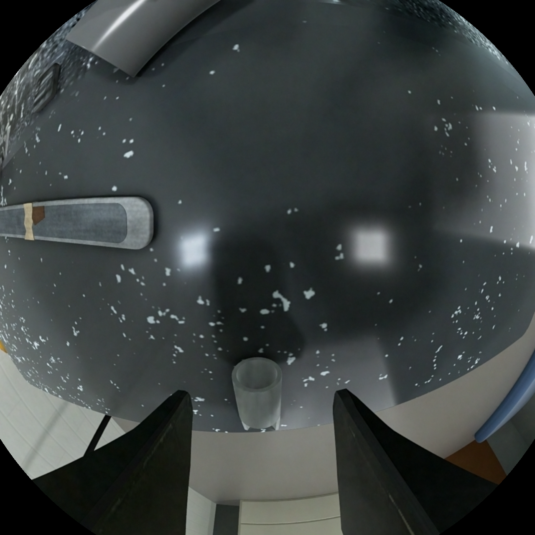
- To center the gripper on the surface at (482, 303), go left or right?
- right
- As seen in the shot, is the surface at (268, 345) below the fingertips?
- no
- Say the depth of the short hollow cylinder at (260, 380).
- roughly 3.8 inches
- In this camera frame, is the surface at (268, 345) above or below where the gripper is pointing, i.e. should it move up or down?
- up
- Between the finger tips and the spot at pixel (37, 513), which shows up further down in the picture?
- the spot at pixel (37, 513)
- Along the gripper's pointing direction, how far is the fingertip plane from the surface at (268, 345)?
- roughly 0.9 inches
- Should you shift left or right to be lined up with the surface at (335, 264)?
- right
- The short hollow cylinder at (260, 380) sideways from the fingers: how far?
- left 0.1 inches
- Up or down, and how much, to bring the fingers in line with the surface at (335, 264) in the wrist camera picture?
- up 2.4 inches
